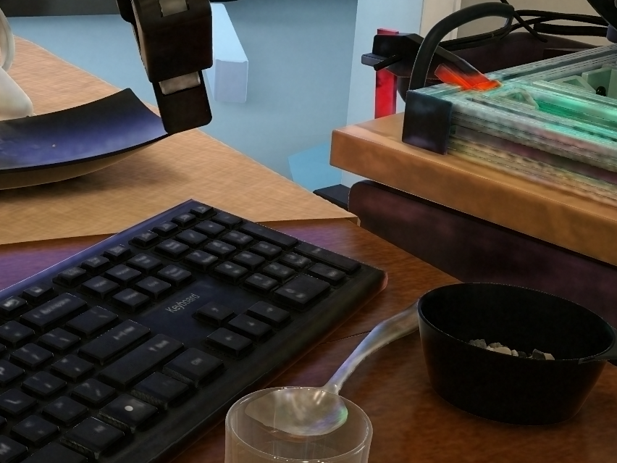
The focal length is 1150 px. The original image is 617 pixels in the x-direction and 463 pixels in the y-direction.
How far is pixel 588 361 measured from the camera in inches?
20.29

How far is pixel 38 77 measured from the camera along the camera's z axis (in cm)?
103.8

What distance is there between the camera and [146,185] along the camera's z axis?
2.589ft

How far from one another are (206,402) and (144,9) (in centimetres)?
18.1

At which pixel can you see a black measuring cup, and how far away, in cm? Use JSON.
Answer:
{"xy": [503, 311], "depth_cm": 58.7}

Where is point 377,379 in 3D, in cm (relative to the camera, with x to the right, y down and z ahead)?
(3.4, 7.2, 56.5)

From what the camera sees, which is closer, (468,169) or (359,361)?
(359,361)

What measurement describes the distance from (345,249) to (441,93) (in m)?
0.16

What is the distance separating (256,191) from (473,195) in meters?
0.15

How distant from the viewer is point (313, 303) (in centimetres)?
61.0

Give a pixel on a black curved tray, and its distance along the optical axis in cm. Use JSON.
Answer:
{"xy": [43, 159], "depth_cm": 76.2}

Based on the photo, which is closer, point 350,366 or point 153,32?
point 153,32

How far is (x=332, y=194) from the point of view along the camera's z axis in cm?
93.9

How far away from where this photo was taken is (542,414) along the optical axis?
528 mm

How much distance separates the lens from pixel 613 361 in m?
0.75

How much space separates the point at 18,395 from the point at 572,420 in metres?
0.25

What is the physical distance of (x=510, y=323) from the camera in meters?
0.59

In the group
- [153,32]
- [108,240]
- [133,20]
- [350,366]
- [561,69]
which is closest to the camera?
[153,32]

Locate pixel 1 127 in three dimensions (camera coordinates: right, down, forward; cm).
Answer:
(-21.5, -7.3, 81.1)

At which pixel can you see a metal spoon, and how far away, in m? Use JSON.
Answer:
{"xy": [384, 333], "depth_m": 0.583}

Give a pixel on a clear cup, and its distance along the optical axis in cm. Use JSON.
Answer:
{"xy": [280, 455], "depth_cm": 42.5}
